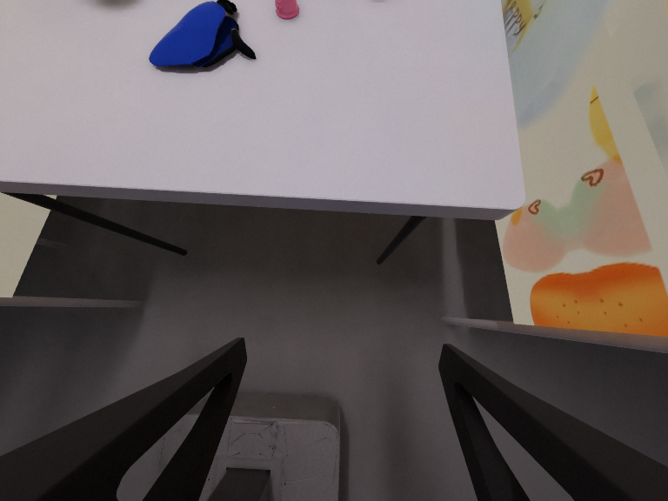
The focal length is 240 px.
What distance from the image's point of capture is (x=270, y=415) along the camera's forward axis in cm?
70.2

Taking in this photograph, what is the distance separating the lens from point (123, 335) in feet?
3.204

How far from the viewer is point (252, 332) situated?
971 millimetres

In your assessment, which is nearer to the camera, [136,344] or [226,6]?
[226,6]

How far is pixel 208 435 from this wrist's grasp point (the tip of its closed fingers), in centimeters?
5.7

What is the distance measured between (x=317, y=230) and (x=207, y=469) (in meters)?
1.002

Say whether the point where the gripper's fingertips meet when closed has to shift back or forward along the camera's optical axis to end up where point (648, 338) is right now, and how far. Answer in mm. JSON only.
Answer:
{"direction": "forward", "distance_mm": 211}

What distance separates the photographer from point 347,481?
0.846 meters

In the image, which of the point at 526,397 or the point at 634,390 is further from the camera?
the point at 634,390

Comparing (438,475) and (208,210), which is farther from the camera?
(208,210)

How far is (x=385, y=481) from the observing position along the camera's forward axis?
0.844 metres

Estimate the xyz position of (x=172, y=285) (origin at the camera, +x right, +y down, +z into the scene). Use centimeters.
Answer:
(-69.1, 15.1, 102.2)

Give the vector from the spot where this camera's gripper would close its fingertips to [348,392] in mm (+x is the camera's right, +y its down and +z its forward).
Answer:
(52, 498, 804)

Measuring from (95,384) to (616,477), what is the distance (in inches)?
55.66

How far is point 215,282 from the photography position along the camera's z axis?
1.023 m

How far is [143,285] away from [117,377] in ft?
1.186

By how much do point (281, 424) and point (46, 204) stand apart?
0.799 metres

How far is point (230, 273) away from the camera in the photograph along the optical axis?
40.57 inches

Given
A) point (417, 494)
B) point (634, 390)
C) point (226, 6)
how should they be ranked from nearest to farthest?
point (226, 6) → point (417, 494) → point (634, 390)

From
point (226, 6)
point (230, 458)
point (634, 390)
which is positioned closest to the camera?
point (226, 6)

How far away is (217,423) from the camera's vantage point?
88mm

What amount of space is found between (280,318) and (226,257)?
35.9 cm

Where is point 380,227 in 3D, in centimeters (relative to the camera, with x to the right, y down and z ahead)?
(20.8, -10.3, 106.9)

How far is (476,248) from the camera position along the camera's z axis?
1040 millimetres

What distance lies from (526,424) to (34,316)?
1.625 metres

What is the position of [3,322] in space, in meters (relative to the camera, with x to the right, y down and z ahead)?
(-1.382, 0.300, 0.997)

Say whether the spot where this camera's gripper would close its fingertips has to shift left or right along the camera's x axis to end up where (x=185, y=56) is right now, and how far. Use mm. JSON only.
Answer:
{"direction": "left", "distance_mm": 213}
